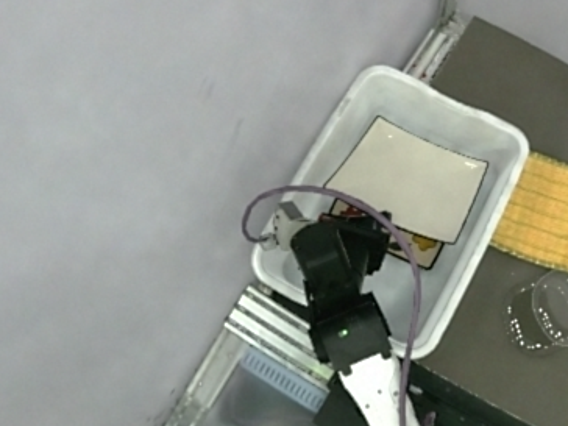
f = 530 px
Operator: What's the z-distance of the spot at (314, 189) from the camera? (Unit: inches) Number only.
Robot: 21.4
Operator: Taking depth into account, what's the distance between the spot at (7, 244) and the white square plate @ (434, 203)? (Unit: inches) Number only.
Robot: 24.4
Operator: Camera-to-spot at (7, 39) range? (Unit: inches) Number only.
Robot: 11.3
Operator: Estimate the camera's range to the white square plate @ (434, 203). (Unit: inches) Number only.
Robot: 31.5
Operator: Estimate how far from the lens the spot at (97, 258) is. (Unit: inches) Number only.
Robot: 19.9
Operator: How far from the camera would you say the spot at (71, 120) is? (Unit: inches) Number only.
Robot: 14.9
Operator: quick q: the spot at (206, 406) under 20 inches from the cam? Answer yes or no.
Robot: No
